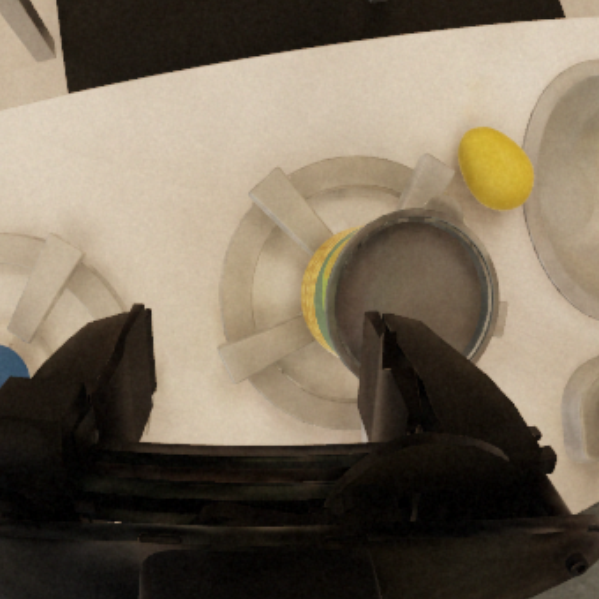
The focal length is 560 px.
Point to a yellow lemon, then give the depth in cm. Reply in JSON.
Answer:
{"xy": [502, 161], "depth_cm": 24.4}

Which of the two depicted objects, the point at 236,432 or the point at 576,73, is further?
the point at 576,73

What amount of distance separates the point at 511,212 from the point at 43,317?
23.4 centimetres

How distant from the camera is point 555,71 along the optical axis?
0.283 meters

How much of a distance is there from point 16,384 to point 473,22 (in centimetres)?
89.3

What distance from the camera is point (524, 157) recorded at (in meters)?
0.246

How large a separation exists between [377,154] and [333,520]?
0.222 metres

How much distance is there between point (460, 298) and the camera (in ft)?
0.660

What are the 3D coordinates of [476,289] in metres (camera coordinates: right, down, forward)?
(0.065, -0.002, 0.202)

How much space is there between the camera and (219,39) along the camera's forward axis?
0.716 meters

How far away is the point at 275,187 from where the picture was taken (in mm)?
234

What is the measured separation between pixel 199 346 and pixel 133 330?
0.149 meters

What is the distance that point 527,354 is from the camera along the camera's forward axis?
0.948 ft

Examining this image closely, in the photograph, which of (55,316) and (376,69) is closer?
(55,316)

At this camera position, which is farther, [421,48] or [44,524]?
[421,48]

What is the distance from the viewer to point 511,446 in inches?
3.01

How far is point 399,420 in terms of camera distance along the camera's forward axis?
9.2 cm

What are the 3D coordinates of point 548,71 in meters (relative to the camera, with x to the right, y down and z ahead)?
(0.146, -0.124, 0.282)
